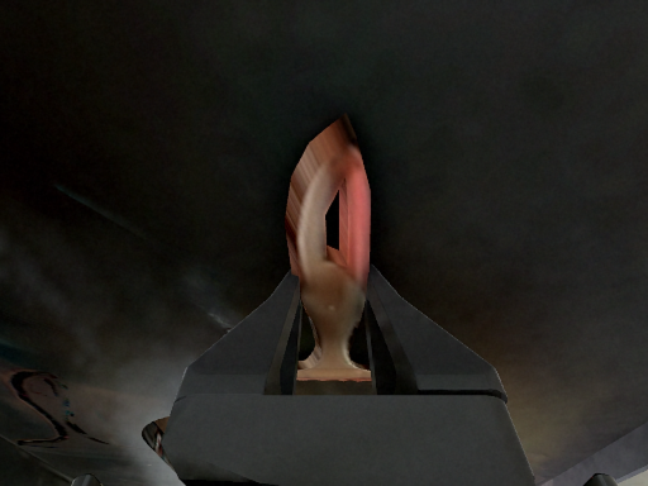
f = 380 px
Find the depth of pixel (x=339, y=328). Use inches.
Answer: Approximately 6.5 in.
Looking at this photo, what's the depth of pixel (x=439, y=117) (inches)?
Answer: Around 4.5 in.
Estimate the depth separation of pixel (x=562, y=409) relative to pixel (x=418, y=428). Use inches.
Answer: Depth difference is 7.6 in.
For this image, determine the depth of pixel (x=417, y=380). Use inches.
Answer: Roughly 3.3 in.
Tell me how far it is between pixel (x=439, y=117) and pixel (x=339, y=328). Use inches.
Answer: Around 3.7 in.
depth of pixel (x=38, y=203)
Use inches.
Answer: It's roughly 5.5 in from the lens.
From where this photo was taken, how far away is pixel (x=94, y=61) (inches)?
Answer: Roughly 4.1 in.
